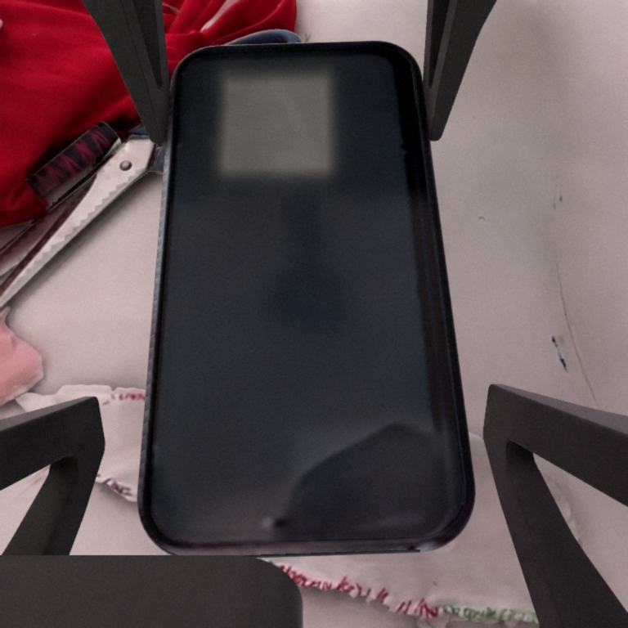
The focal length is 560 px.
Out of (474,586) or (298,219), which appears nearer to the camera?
(298,219)

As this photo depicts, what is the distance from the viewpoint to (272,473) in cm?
13.7

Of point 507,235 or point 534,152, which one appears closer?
point 507,235

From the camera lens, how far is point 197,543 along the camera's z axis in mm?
131

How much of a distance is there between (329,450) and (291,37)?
0.282 m

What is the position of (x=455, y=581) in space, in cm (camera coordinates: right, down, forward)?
(5.8, 11.0, 22.9)

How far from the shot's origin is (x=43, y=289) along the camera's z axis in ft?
0.933

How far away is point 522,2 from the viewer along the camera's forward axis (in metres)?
0.368

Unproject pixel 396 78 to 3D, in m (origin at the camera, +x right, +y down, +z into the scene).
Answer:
(0.027, -0.077, 0.183)

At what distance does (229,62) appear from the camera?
0.186 meters

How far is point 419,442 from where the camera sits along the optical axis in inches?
5.49

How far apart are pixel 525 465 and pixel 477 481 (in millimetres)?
138

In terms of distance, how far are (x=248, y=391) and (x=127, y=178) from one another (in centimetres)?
20.1

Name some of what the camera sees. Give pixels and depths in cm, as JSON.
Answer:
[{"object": "blue handled scissors", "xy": [69, 210], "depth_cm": 29.5}, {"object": "black phone", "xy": [345, 383], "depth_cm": 14.5}]

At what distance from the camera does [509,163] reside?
1.036 ft

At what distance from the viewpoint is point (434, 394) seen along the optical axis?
14.4 cm

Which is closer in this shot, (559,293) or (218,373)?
(218,373)

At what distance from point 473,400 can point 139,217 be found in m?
0.196
